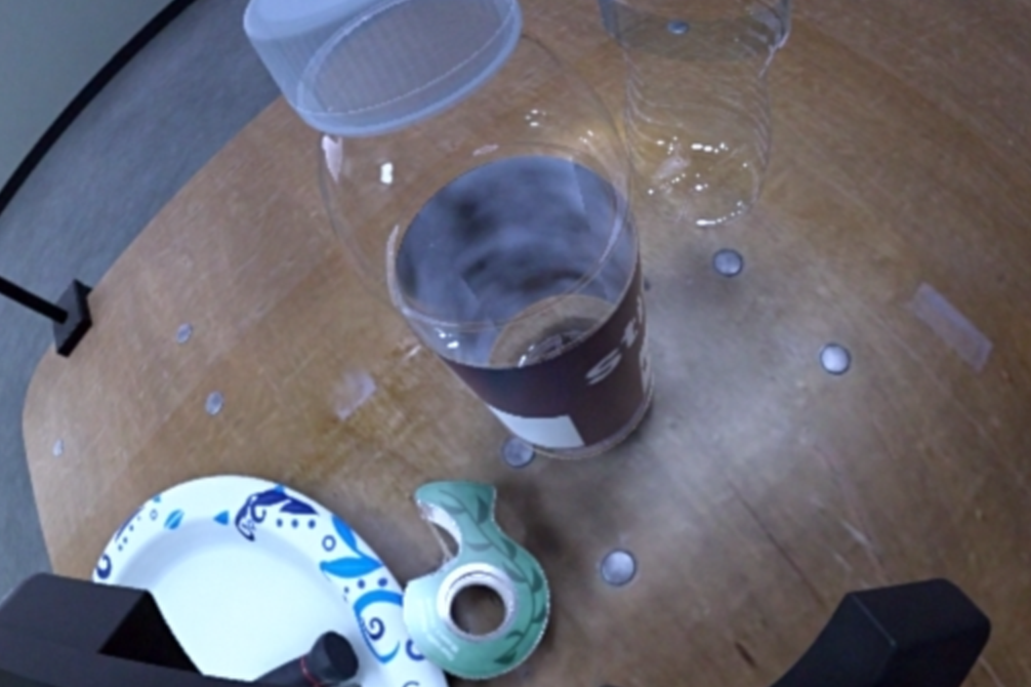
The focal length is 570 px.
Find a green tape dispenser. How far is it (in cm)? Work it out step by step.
Position in the image: (462, 507)
Edges: (476, 481), (476, 678)
Size in the image = 678 - 481 = 197 px
Real size ≈ 7.2 cm
Distance = focal length × real size / size in the image = 570 × 7.2 / 197 = 20.8 cm
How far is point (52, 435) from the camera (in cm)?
35.3
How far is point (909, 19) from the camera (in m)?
0.22
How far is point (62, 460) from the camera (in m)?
0.34
